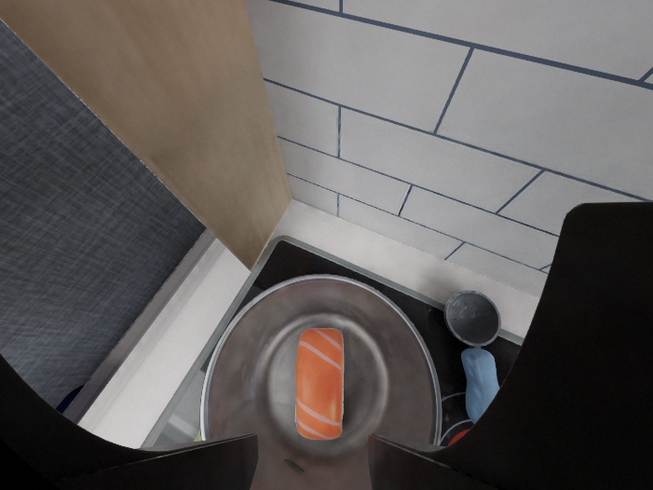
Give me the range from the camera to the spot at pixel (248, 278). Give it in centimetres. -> 20.5
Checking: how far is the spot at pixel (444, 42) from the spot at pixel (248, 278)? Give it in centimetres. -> 18.5
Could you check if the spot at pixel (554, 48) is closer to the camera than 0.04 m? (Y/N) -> N.
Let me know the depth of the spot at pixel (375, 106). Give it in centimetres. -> 12.0
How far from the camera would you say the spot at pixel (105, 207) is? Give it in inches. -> 8.3
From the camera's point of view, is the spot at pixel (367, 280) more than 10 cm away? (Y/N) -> Y.
